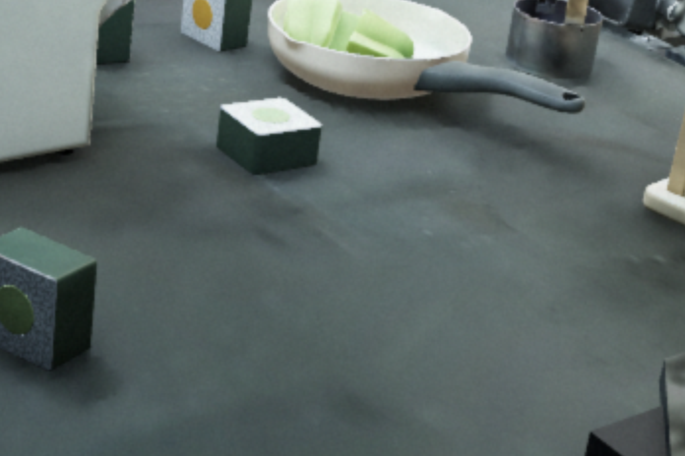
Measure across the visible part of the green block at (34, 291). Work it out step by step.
Real size ≈ 4.5 cm
Opposite edges: (29, 361), (39, 233)
Size in pixels = √((39 − 29)² + (361 − 233)²) = 128 px
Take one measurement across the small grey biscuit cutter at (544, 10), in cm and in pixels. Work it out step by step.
Real size ≈ 5.5 cm
Opposite edges: (514, 5), (602, 21)
Size in pixels = √((602 − 514)² + (21 − 5)²) = 89 px
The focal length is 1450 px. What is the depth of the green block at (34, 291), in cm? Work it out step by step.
Depth = focal length × real size / size in pixels = 1450 × 4.5 / 128 = 51.0 cm
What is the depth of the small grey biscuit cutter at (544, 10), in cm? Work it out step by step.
Depth = focal length × real size / size in pixels = 1450 × 5.5 / 89 = 89.6 cm
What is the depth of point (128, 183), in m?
0.657
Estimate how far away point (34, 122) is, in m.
0.650
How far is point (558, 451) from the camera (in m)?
0.506
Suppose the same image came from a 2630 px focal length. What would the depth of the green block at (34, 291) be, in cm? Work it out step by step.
Depth = focal length × real size / size in pixels = 2630 × 4.5 / 128 = 92.5 cm
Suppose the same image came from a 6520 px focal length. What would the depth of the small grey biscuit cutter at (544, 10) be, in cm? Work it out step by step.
Depth = focal length × real size / size in pixels = 6520 × 5.5 / 89 = 402.9 cm
